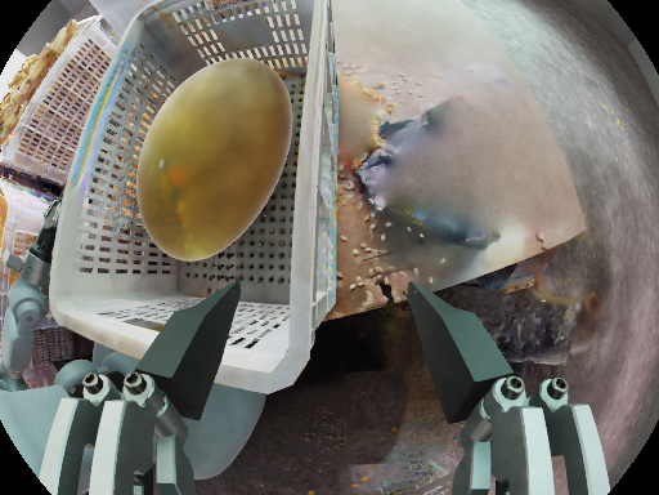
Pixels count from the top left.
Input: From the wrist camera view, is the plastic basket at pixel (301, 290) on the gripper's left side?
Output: yes
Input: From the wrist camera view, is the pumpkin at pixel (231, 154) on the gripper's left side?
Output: yes
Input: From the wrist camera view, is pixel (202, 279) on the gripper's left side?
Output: yes
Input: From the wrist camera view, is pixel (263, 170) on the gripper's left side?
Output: yes
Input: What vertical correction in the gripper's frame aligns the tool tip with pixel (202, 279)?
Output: down: 6.9 inches
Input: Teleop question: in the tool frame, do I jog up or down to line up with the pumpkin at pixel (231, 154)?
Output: up
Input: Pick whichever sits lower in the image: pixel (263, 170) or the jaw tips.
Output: the jaw tips
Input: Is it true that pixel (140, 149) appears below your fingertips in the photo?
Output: no
